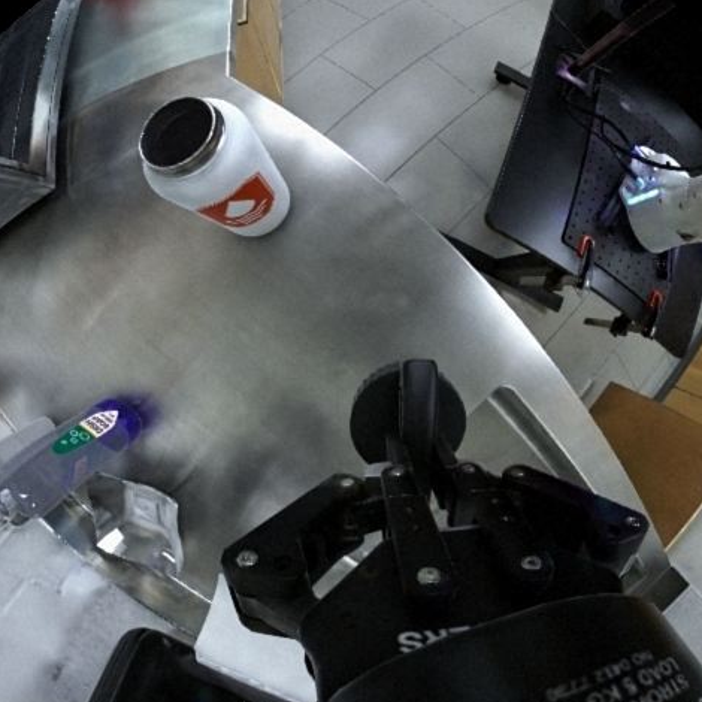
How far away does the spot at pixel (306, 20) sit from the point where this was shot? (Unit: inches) Approx. 42.3 in
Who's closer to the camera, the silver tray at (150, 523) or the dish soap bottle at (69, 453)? The dish soap bottle
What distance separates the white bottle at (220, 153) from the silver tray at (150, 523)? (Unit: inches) Approx. 22.7 in
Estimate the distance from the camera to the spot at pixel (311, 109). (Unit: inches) Approx. 45.7 in
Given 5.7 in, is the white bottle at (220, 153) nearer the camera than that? No
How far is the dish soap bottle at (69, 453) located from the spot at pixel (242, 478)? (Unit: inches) Approx. 10.0 in
